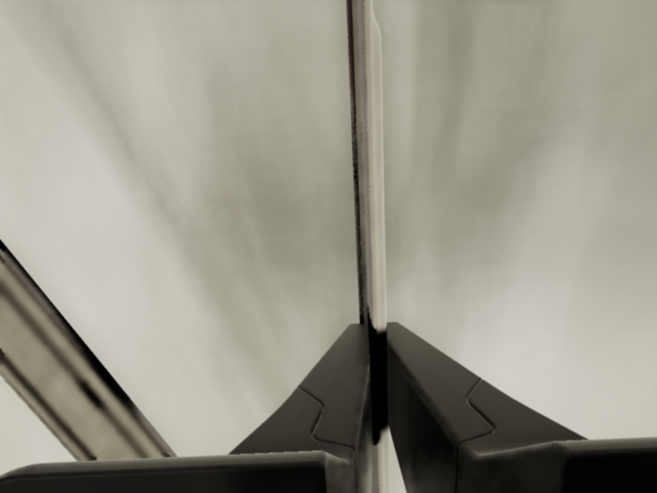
[request] the depth at the point at column 192, row 307 in cm? Answer in JSON.
[reply] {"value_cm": 14}
[request] Looking at this photo, is the point at column 616, row 35 or the point at column 224, row 364 farther from where the picture was taken? Answer in JSON.
[reply] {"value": "point at column 224, row 364"}
[request] Tell me the distance between the point at column 70, row 384 and the point at column 192, row 307. (Unit: cm) Answer in JSON.
[reply] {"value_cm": 4}
[request] depth of the point at column 118, row 180
(Unit: cm) Answer in JSON.
[reply] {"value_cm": 13}
[request] Tell me the distance from the camera to the point at column 415, row 346. (Unit: cm) Answer in JSON.
[reply] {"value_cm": 9}
[request] I want to know how far the point at column 118, row 180 is from the point at column 546, row 317. (Unit: cm) Answer in JSON.
[reply] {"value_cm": 12}
[request] Does the gap between the lens and the point at column 546, row 317 exceed 30 cm? Answer in JSON.
[reply] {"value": false}
[request] What's the 3D distance the point at column 415, row 346 to the point at column 616, row 35 in cm? Answer in JSON.
[reply] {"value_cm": 9}
